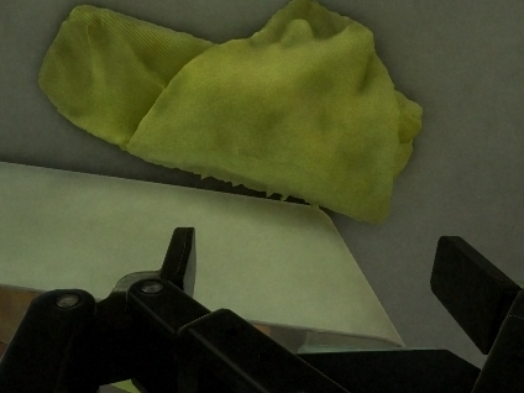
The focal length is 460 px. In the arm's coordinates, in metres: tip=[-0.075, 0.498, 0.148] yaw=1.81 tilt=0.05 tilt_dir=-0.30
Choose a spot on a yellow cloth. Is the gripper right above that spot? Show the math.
Yellow cloth: pixel (352, 122)
Where the gripper would land: (286, 149)
Error right in the image: about 0.041 m
Error up in the image: about 0.015 m
Image right, in the arm's axes = (cos(yaw), sin(yaw)) = (cos(1.81), sin(1.81)) = (-0.237, 0.972)
Image up, in the arm's axes = (-sin(yaw), cos(yaw)) = (-0.972, -0.237)
Move = error right * image right + error up * image up = 0.041 * (-0.237, 0.972) + 0.015 * (-0.972, -0.237) = (-0.024, 0.036) m
New position = tip + move = (-0.075, 0.498) + (-0.024, 0.036) = (-0.099, 0.534) m
Distance to move = sqrt((-0.024)^2 + 0.036^2) = 0.043 m
Lined up (within 0.02 m)? 0.043 >= 0.02, so no
